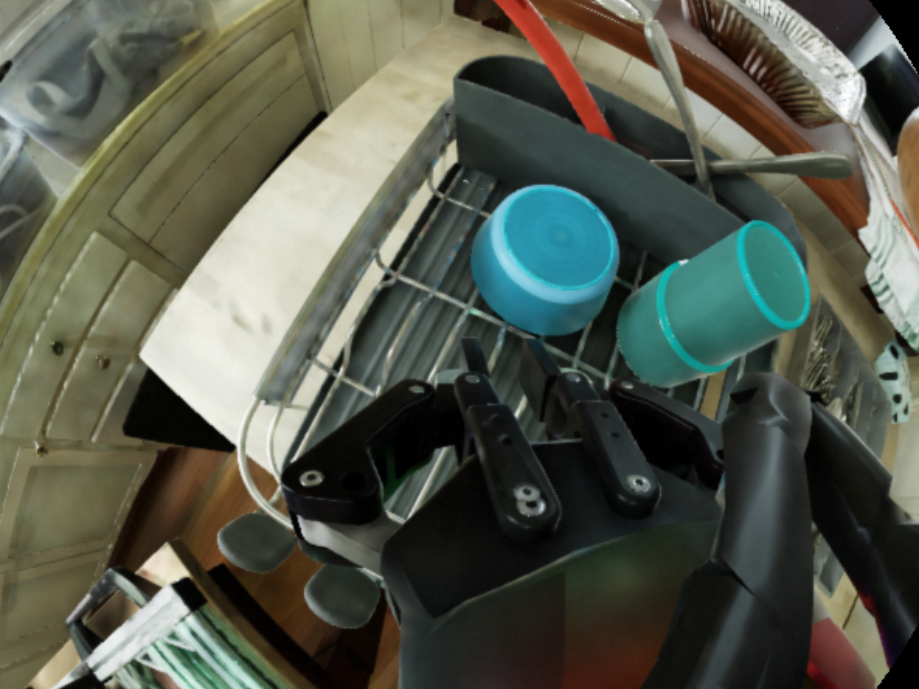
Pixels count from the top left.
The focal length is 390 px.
[request] How much do I need to move up or down, in my own frame, to center the gripper on the blue bowl near (568, 255)?
[1] down 31 mm
[2] up 31 mm
[reply] 2
[request] How far from the tips of my gripper is the teal cup near (719, 320)?
[1] 137 mm
[2] 94 mm
[reply] 1
[request] Relative move from jaws to the long handled utensil near (815, 169)?
[1] right 229 mm, up 124 mm, forward 25 mm
[2] right 229 mm, down 124 mm, forward 25 mm
[3] left 229 mm, down 124 mm, forward 25 mm
[4] left 229 mm, up 124 mm, forward 25 mm
[reply] 1
[request] To line the hand up with the metal utensil near (672, 75), how far left or right, and how far up or down?
[1] left 117 mm, down 159 mm
[2] right 117 mm, down 159 mm
[3] right 117 mm, up 159 mm
[4] left 117 mm, up 159 mm
[reply] 3
[request] What's the tool-frame vertical offset between the gripper's line and the surface at (645, 275)?
[reply] up 8 mm
[request] How far apart sideways are the gripper tips and the surface at (645, 275), and in what direction?
[1] right 171 mm
[2] left 171 mm
[reply] 1
[request] Tell me how the hand must move, in its own frame, to be at the surface at (620, 121).
[1] left 118 mm, up 136 mm, forward 131 mm
[2] right 118 mm, up 136 mm, forward 131 mm
[3] left 118 mm, down 136 mm, forward 131 mm
[4] right 118 mm, down 136 mm, forward 131 mm
[reply] 2
